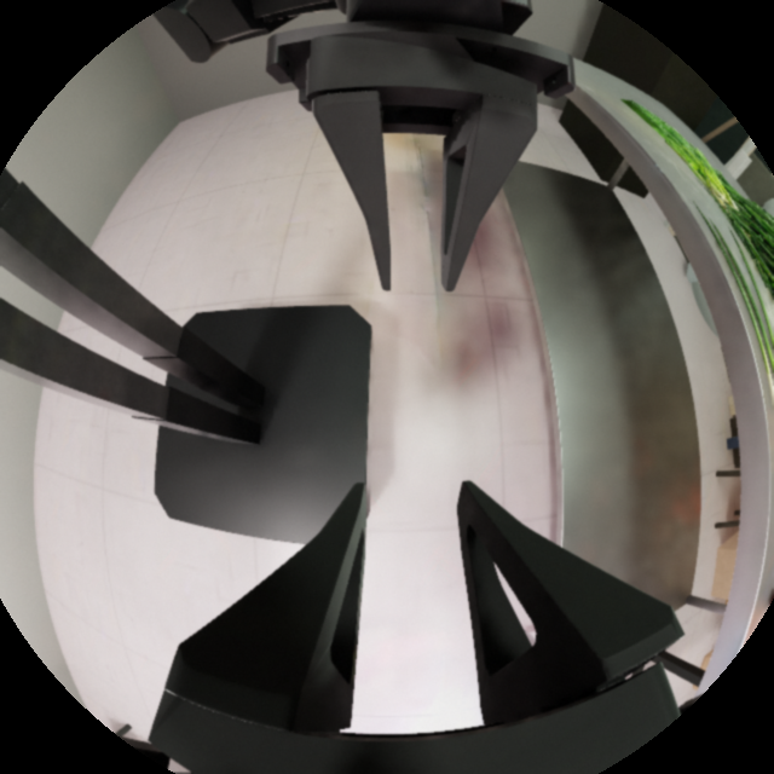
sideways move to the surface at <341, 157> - 0.02 m to the left
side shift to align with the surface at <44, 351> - 0.32 m to the left
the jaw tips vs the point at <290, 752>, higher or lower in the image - higher
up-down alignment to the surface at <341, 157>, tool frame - 0.11 m up
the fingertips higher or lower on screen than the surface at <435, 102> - lower
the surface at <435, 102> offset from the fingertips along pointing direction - 0.03 m
